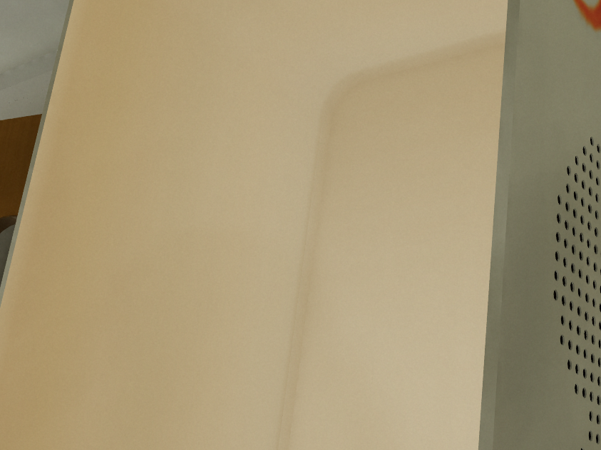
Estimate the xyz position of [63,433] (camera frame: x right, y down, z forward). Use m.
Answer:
(-0.054, 0.047, 0.205)

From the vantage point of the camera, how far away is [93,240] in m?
0.218

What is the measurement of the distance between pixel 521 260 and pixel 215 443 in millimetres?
136

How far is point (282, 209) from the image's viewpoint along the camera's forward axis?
269mm

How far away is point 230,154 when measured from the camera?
256 mm

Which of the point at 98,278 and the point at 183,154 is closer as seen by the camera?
the point at 98,278

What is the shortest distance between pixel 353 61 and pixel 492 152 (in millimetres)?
58

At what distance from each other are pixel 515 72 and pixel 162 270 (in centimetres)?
12.7

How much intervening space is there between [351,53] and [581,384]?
15.9cm

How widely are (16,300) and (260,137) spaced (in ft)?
0.303

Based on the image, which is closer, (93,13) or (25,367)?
(25,367)

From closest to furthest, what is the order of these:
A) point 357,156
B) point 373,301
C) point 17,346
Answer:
1. point 17,346
2. point 373,301
3. point 357,156

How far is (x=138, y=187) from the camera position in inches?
9.07

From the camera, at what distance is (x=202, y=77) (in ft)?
0.825

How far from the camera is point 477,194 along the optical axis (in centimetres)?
24.2

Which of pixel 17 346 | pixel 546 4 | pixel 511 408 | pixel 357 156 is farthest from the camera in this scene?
pixel 357 156

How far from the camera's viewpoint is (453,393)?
0.742 ft

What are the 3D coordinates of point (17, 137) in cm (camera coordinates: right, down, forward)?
(-10.5, -3.3, 33.9)

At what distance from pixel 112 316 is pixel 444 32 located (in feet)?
0.396

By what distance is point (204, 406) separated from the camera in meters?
0.237

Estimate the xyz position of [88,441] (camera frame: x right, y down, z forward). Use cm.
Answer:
(-4.9, 5.0, 21.0)

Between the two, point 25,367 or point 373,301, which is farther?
point 373,301

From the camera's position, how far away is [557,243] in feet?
0.442
